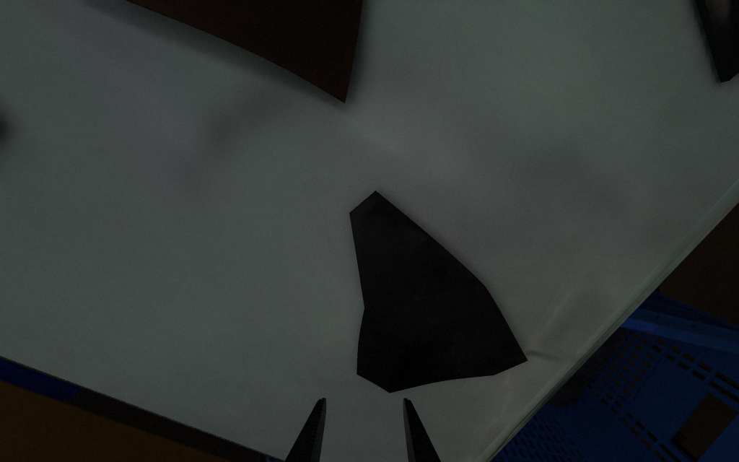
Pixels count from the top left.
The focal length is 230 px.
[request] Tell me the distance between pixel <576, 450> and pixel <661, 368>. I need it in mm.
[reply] about 268 millimeters
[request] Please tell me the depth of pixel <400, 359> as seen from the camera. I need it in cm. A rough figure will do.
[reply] about 13 centimeters
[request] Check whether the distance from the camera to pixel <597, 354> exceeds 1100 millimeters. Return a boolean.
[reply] false
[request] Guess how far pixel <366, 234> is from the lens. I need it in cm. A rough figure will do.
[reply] about 12 centimeters
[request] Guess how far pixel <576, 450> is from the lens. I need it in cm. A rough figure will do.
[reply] about 56 centimeters
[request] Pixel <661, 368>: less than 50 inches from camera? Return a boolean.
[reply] true
